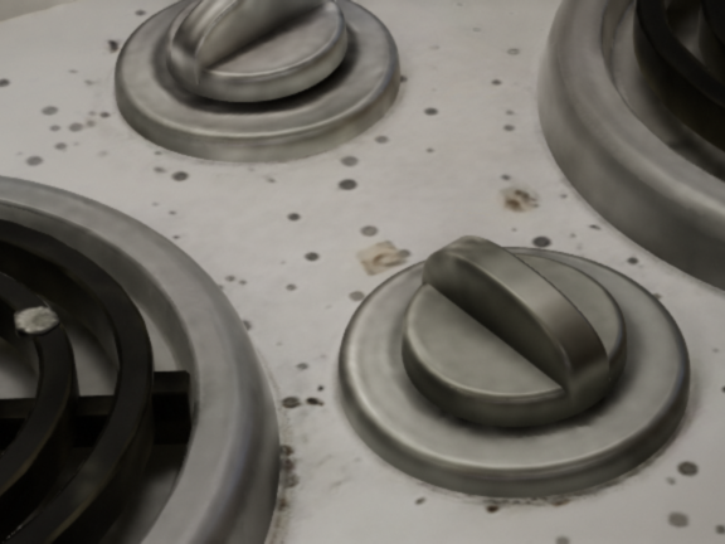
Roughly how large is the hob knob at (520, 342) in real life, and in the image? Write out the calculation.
Actual size: about 3.4 cm
Edges: (406, 308), (621, 373)
Apparent size = sqrt((621 - 406)^2 + (373 - 308)^2) = 225 px
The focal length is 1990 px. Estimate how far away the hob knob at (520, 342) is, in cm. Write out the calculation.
Depth = focal length * actual size / apparent size = 1990 * 3.4 / 225 = 30.1 cm
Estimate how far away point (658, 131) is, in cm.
34.3
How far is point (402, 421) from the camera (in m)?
0.292
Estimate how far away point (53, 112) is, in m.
0.370
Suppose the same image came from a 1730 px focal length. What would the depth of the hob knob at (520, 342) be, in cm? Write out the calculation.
Depth = focal length * actual size / apparent size = 1730 * 3.4 / 225 = 26.1 cm
